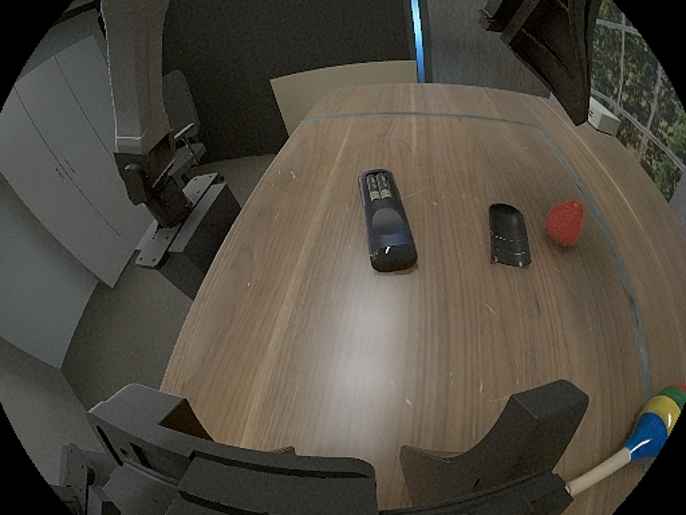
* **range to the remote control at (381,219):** 23 centimeters.
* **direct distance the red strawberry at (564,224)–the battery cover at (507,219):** 6 centimeters.
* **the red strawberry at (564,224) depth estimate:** 18 centimeters.
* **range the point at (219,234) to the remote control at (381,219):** 27 centimeters.
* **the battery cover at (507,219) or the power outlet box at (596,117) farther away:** The power outlet box.
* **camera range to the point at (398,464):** 13 centimeters.
